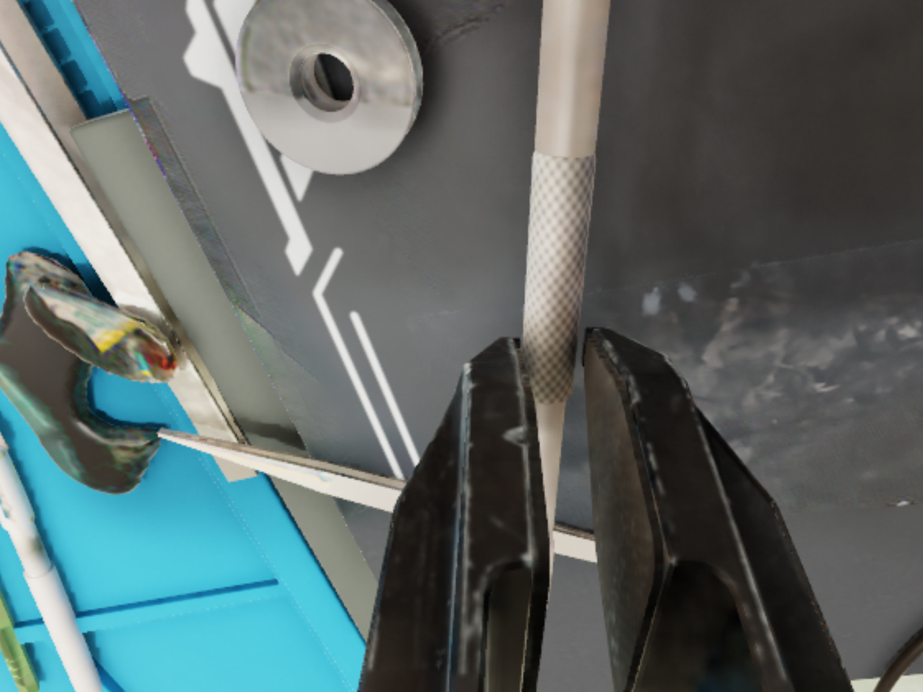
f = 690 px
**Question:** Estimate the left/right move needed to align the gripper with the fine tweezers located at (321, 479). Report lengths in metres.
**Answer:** 0.050 left

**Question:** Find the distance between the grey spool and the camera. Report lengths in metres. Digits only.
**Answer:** 0.107

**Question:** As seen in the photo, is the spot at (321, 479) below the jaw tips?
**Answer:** yes

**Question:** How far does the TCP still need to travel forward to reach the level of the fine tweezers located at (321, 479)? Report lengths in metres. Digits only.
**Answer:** 0.029

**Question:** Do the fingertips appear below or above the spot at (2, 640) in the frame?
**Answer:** above

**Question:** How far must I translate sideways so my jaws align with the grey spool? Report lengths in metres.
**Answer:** 0.031 left

